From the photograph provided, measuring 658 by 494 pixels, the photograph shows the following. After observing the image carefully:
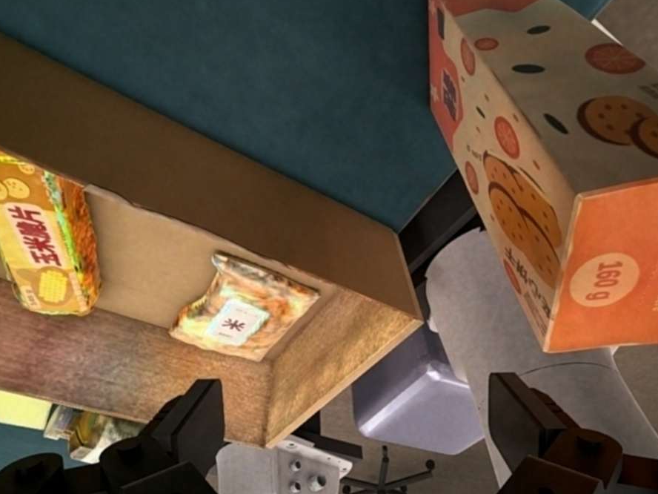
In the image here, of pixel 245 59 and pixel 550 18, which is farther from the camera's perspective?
pixel 245 59

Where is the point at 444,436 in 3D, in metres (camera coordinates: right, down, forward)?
(0.174, 0.284, 0.657)

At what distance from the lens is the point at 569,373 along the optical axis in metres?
0.301

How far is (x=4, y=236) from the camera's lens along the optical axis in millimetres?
345

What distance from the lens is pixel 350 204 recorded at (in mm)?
401

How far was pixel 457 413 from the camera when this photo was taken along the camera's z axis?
61.0 cm

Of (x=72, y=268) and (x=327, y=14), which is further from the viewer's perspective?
(x=72, y=268)

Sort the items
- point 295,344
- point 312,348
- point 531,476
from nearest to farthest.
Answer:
point 531,476, point 312,348, point 295,344

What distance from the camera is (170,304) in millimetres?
475

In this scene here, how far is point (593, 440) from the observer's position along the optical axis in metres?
0.092

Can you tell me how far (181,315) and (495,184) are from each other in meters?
0.366

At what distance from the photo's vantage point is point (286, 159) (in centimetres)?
36.8

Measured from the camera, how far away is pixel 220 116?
1.119 feet

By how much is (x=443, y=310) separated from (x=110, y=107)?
0.318 metres

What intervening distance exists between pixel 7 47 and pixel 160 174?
12.8 cm

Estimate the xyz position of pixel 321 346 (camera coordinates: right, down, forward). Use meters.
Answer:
(-0.007, 0.102, 0.451)

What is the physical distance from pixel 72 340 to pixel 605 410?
455mm
